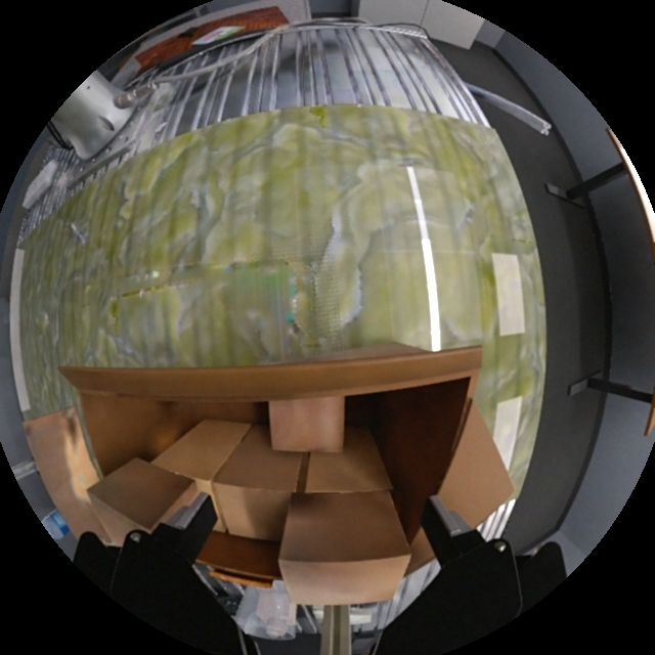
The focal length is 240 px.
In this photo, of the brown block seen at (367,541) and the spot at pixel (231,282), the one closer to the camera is the brown block seen at (367,541).
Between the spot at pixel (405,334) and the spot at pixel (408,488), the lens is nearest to the spot at pixel (408,488).
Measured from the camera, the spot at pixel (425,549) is 8.6cm away.
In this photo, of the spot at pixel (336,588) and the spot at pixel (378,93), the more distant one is the spot at pixel (378,93).
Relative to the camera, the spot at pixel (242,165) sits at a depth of 22.6cm.
